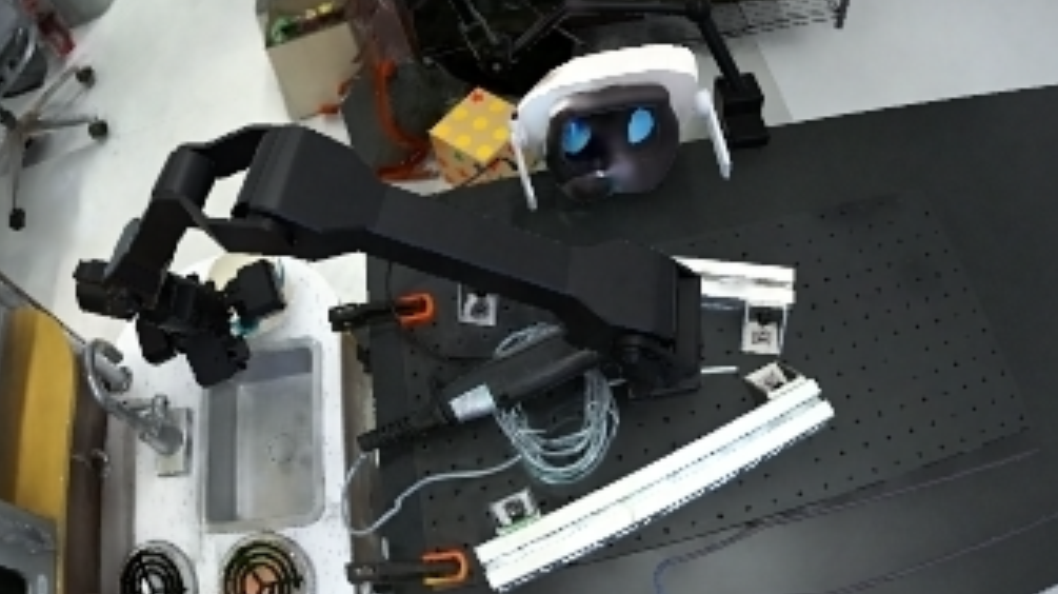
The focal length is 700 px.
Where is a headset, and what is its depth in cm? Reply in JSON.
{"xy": [623, 124], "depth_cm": 70.0}
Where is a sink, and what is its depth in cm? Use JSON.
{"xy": [282, 406], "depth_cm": 90.3}
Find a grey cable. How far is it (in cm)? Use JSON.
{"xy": [525, 447], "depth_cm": 62.0}
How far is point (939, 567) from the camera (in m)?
0.55
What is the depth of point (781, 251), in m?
0.71
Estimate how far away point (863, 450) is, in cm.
60.5
